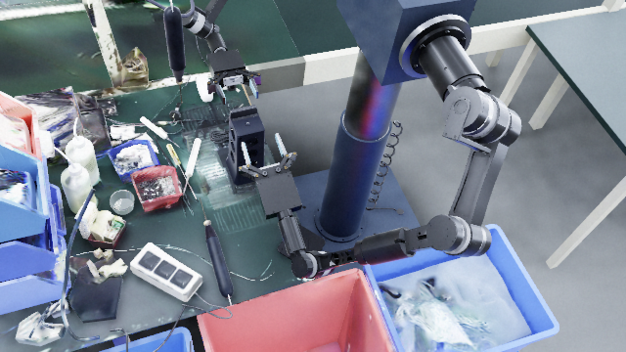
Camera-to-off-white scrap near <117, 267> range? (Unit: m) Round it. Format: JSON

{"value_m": 1.5}

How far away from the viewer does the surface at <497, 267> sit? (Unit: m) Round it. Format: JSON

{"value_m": 1.8}

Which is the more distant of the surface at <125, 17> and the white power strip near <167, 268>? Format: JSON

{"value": "surface at <125, 17>"}

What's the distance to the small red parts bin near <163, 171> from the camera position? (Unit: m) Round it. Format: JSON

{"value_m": 1.6}

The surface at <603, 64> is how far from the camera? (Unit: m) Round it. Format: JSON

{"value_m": 2.2}

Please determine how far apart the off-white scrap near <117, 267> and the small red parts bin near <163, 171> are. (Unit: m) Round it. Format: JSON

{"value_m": 0.3}

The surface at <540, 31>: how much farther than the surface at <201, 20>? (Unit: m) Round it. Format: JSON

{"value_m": 0.5}

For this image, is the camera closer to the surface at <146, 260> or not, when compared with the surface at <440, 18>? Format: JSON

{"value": false}

